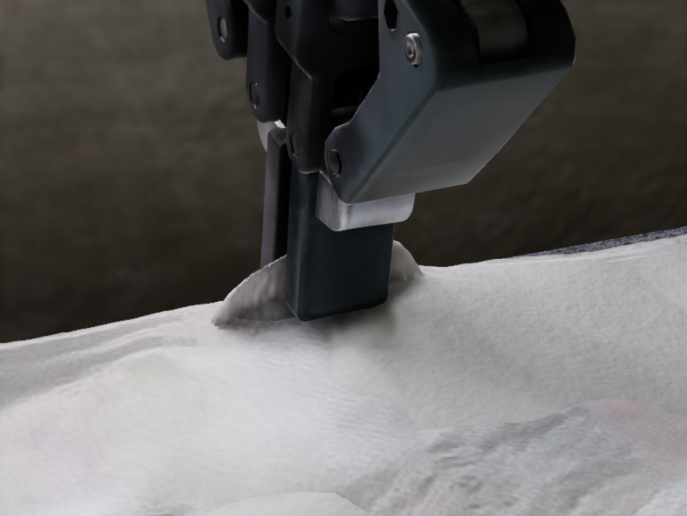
The surface at (6, 169) lies at a distance from the surface at (50, 449) of about 14.2 centimetres.
From the lens, the surface at (6, 169) is about 49.8 centimetres away.
Along the camera's viewing axis, the surface at (50, 449) is 37.3 centimetres out.
The distance of the surface at (76, 273) from the surface at (112, 76) is about 5.7 centimetres.
